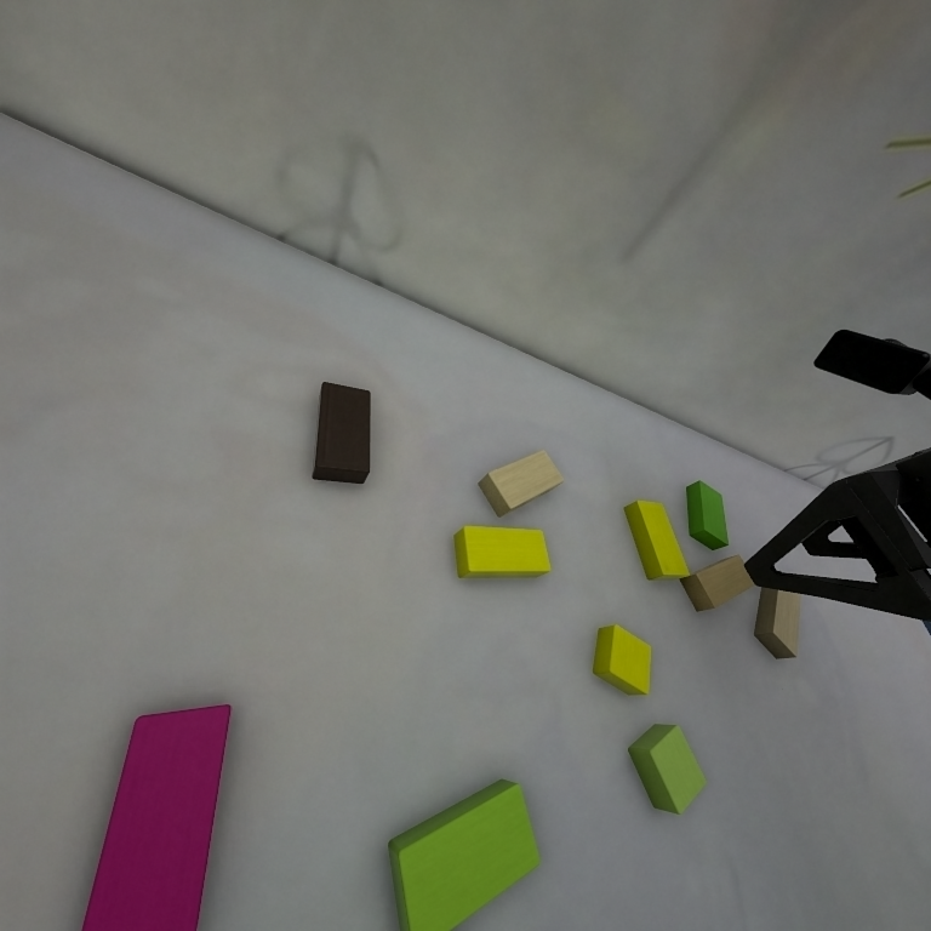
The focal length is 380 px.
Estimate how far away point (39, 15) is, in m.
0.202
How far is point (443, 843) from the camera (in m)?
0.141
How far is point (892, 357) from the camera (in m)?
0.197
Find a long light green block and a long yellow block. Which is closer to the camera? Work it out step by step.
Long light green block: pixel (485, 826), depth ≈ 14.9 cm
Long yellow block: pixel (477, 554), depth ≈ 20.6 cm
Depths: 14.9 < 20.6
Closer: long light green block
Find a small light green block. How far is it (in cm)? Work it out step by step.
Position in the image: (677, 765)
Edges: (642, 781), (693, 756)
Size in the image = √((693 - 642)² + (781 - 756)²) = 57 px
Actual size ≈ 3.1 cm
Distance = focal length × actual size / size in the image = 380 × 3.1 / 57 = 20.7 cm
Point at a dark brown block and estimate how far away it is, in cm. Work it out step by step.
Position in the image: (348, 426)
Edges: (316, 430), (370, 435)
Size in the image = √((370 - 316)² + (435 - 430)²) = 54 px
Actual size ≈ 2.9 cm
Distance = focal length × actual size / size in the image = 380 × 2.9 / 54 = 20.4 cm
